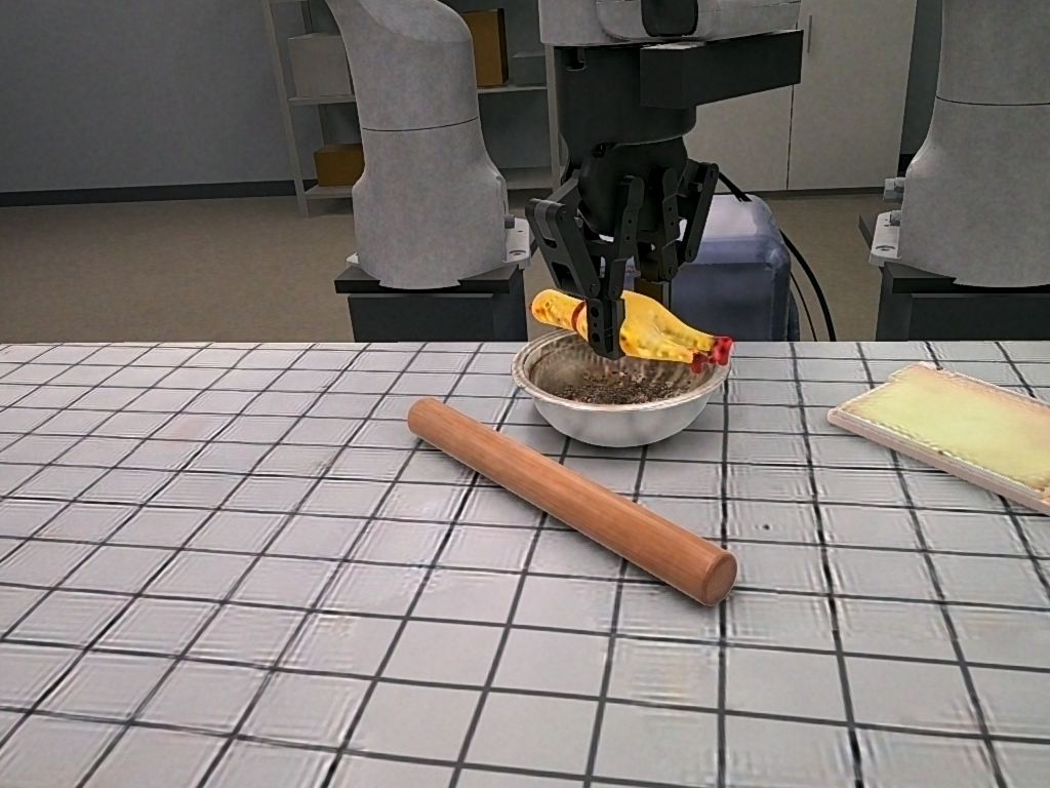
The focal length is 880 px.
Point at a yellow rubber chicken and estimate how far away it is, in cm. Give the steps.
Position in the image: (656, 339)
Edge pixels: (623, 321), (729, 350)
Size in the image = sqrt((729 - 623)**2 + (350 - 321)**2) = 110 px
Real size ~ 6.2 cm
Distance from the camera = focal length * real size / size in the image = 880 * 6.2 / 110 = 49.6 cm
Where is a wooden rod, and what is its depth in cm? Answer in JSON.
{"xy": [656, 548], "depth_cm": 40.8}
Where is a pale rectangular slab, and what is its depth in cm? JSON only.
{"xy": [979, 424], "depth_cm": 50.9}
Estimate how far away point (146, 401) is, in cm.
64.7
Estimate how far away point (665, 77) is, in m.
0.394
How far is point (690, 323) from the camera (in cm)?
82.8
